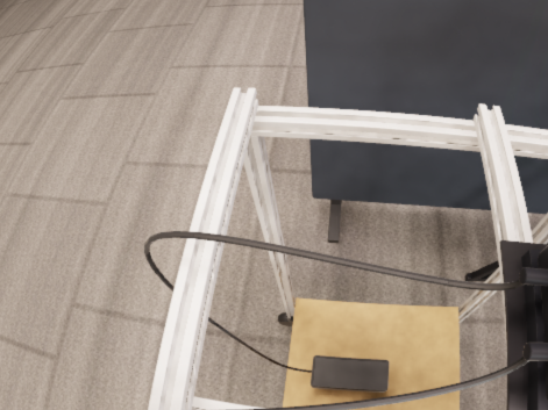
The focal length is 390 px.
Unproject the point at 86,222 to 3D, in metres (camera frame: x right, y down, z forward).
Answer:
(-0.592, 0.056, 1.141)

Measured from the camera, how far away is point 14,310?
999mm

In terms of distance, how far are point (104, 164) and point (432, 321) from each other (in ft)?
3.667

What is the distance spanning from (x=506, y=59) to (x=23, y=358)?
4.520ft

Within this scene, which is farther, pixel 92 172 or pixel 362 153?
pixel 92 172

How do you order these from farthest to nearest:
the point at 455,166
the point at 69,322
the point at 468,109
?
the point at 69,322, the point at 455,166, the point at 468,109

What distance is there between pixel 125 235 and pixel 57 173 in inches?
16.99

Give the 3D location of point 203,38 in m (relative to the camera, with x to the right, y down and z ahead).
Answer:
(-0.321, -0.727, 1.599)

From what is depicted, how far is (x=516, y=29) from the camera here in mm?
514

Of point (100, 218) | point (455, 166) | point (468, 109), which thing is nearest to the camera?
point (468, 109)

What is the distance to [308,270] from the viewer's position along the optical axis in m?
0.987

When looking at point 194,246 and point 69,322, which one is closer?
point 194,246

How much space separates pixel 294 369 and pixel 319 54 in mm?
568

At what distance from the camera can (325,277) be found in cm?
97.2

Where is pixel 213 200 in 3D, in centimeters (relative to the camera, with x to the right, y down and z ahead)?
(-4.2, -0.3, 27.1)

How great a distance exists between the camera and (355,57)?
64.2 centimetres

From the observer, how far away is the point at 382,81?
2.223 feet

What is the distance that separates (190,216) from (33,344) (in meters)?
0.613

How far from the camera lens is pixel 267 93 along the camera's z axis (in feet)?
4.445

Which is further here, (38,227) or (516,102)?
(38,227)

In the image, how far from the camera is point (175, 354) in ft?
0.708

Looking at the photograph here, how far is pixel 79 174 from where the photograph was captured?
125.2 centimetres

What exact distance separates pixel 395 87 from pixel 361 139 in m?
0.421
